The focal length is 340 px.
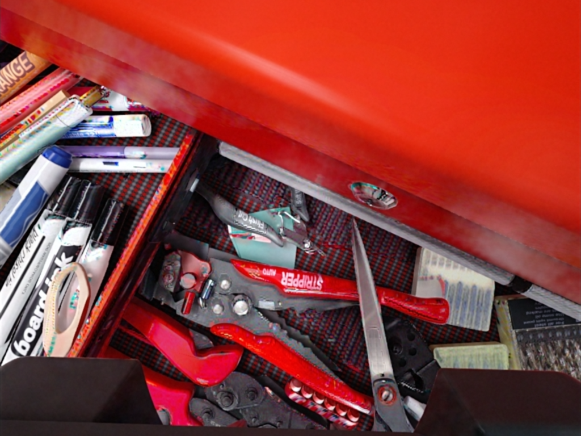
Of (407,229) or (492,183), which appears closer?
(492,183)

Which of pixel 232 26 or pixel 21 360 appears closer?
pixel 21 360

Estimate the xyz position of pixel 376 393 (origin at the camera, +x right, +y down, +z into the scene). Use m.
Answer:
(0.053, 0.107, 0.208)

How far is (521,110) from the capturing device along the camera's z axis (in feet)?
0.31

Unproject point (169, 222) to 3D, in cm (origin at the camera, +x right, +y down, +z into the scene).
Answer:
(-6.7, 0.2, 18.9)

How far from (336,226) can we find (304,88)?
6.46 inches

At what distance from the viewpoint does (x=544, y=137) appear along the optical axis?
0.09m

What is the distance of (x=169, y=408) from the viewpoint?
215 mm

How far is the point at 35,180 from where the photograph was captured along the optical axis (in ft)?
0.60

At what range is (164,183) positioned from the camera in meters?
0.18

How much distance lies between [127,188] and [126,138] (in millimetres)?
32

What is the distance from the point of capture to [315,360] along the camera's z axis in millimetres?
224

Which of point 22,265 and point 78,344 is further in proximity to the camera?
point 22,265

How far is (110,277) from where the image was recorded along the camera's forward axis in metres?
0.17

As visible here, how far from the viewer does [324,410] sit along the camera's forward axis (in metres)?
0.22

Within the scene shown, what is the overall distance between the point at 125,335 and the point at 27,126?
14.7cm

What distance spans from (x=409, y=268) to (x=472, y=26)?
7.04 inches
